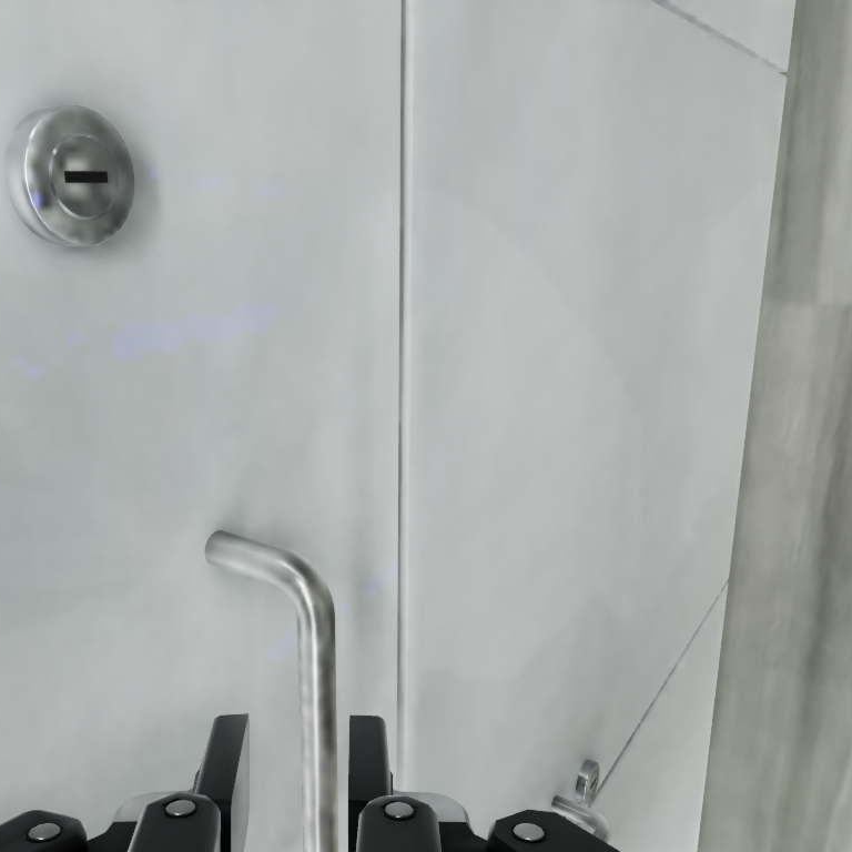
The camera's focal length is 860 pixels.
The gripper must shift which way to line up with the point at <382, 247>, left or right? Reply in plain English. I'm going with right.
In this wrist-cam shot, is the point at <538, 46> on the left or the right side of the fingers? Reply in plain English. right
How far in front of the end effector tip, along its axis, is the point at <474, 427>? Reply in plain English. About 12.0cm along the axis.
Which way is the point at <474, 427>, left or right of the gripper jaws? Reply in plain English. right
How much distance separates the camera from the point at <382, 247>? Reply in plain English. I'd estimate 22.8cm.
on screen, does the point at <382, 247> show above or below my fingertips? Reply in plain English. In the image, the point at <382, 247> is above the fingertips.
